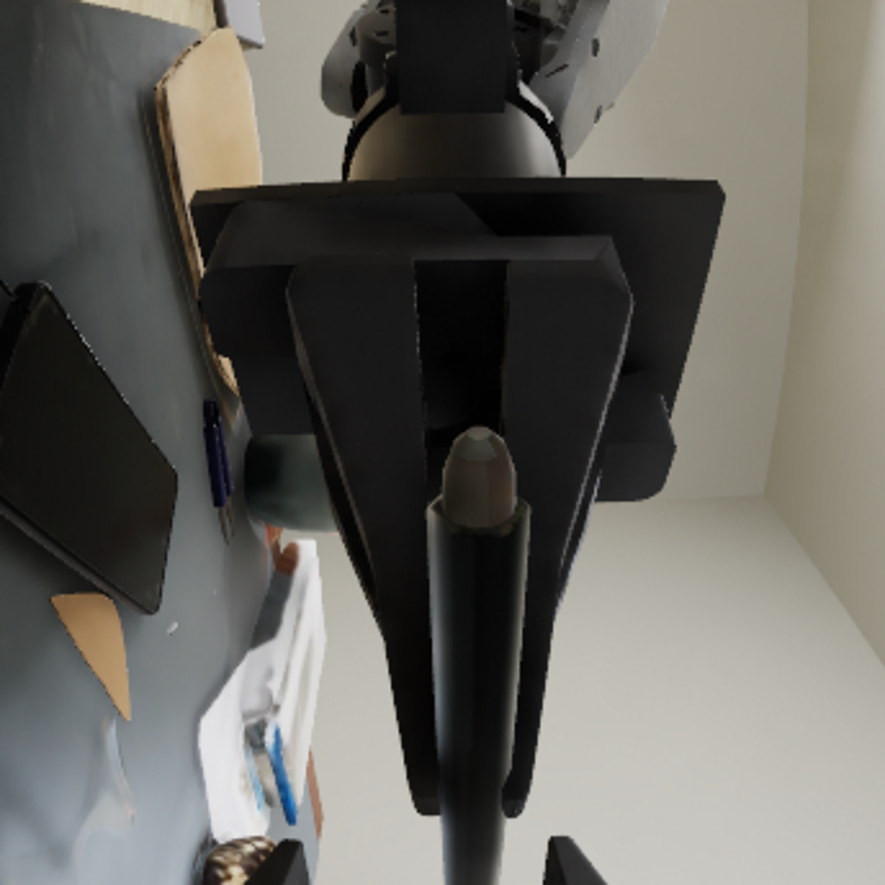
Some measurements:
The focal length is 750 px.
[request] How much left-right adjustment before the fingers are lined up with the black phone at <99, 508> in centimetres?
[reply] 13.7 centimetres to the left
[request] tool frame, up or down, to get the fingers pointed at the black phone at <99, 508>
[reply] Down
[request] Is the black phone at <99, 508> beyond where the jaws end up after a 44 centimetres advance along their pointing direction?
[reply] Nope
